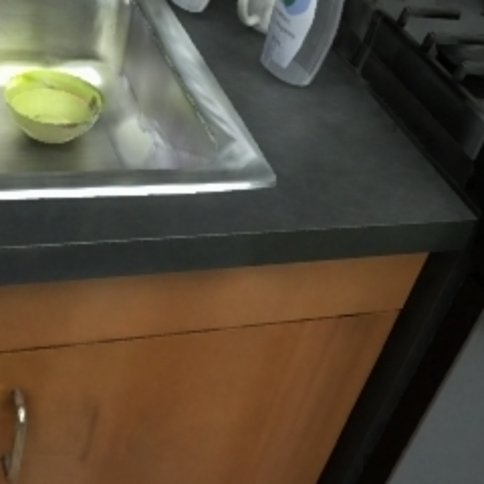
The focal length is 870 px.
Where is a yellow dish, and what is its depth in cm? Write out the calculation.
Position in the image: (51, 91)
Opposite edges: (8, 106), (104, 106)
Span in pixels = 104 − 8 = 96 px
Actual span ≈ 11.0 cm
Distance from the camera = focal length × actual span ÷ span in pixels = 870 × 11.0 ÷ 96 = 99.7 cm
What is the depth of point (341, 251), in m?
0.790
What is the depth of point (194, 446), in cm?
95.1
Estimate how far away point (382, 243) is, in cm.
80.3
